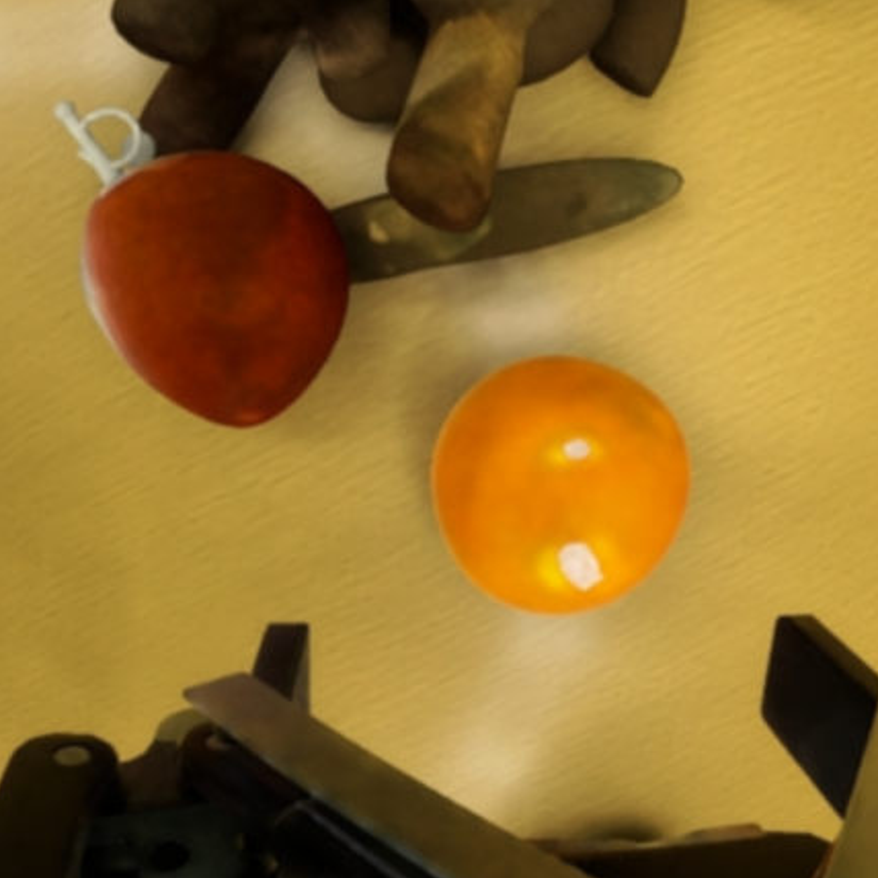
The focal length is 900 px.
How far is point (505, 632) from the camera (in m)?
0.30
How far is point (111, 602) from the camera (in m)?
0.30
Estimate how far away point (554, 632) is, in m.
0.30
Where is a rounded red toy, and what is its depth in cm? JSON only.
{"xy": [212, 325], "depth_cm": 20.7}
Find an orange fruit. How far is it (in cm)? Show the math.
Position in the image: (559, 524)
Opposite edges: (430, 485), (691, 485)
Size in pixels = 691 − 430 = 261 px
Actual size ≈ 7.4 cm
Distance = focal length × actual size / size in pixels = 900 × 7.4 / 261 = 25.5 cm
